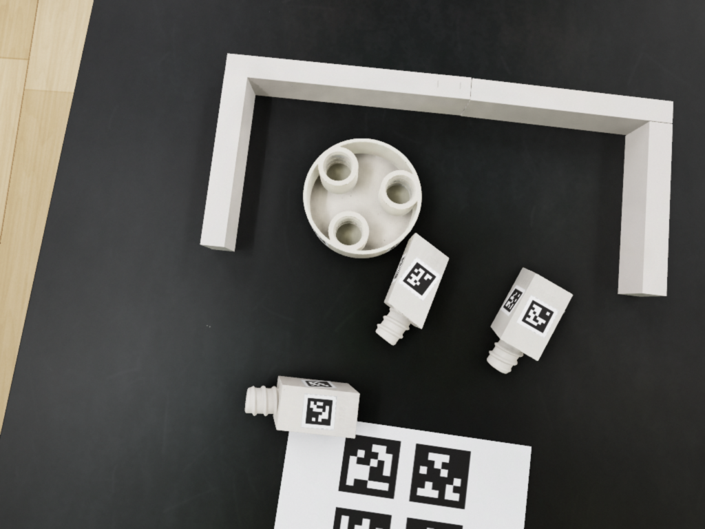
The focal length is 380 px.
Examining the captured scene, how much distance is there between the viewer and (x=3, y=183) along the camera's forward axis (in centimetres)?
109.1

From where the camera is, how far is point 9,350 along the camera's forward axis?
3.434ft

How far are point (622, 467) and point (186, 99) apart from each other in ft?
1.666

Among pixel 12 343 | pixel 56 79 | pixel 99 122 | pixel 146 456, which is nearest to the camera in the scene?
pixel 146 456

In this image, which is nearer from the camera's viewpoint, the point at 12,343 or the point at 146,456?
the point at 146,456

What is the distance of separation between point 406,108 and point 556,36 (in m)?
0.163

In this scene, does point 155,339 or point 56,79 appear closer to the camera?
point 155,339

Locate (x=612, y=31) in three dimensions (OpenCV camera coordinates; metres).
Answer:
(0.250, -0.224, 0.365)

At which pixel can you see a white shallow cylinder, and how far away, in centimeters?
(351, 212), 31.6 centimeters

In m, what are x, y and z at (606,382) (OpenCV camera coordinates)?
(0.222, 0.104, 0.334)

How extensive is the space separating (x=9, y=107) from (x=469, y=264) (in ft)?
4.677

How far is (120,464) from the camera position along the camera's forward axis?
1.059ft

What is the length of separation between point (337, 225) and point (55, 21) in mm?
1384

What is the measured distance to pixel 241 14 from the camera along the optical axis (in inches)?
14.29

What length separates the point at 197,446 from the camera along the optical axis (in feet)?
1.065

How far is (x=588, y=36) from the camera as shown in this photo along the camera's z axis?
0.365 meters

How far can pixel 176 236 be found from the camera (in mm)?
342

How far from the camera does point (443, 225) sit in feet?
1.133
